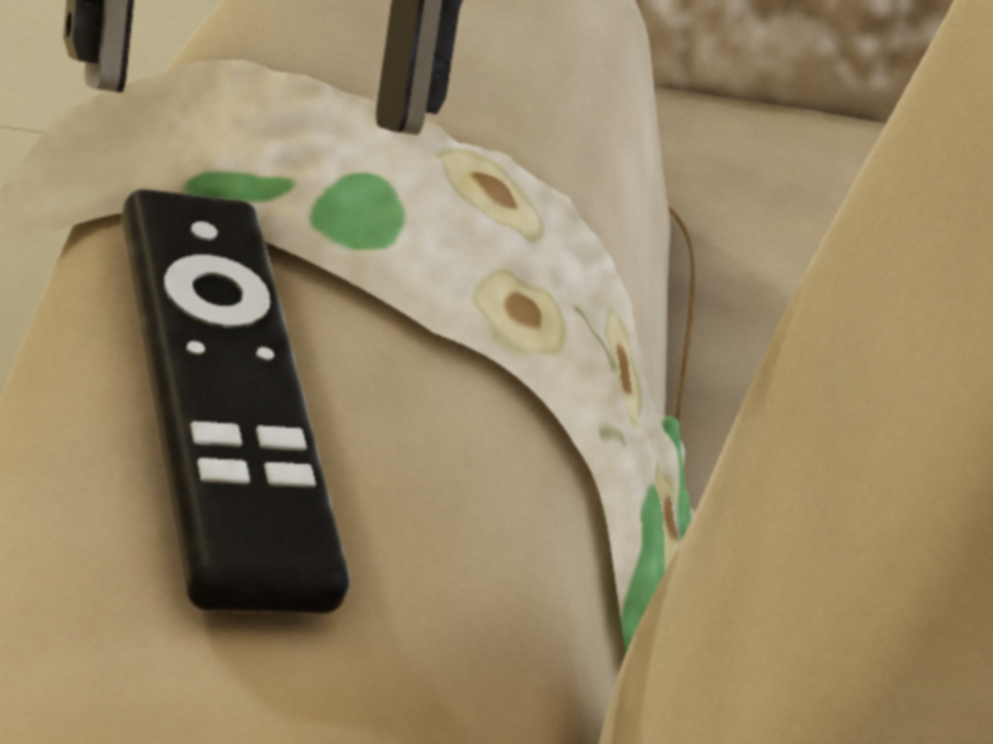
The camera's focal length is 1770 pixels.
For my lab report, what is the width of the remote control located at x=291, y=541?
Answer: 1.7 inches
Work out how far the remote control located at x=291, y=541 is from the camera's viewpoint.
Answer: 17.9 inches
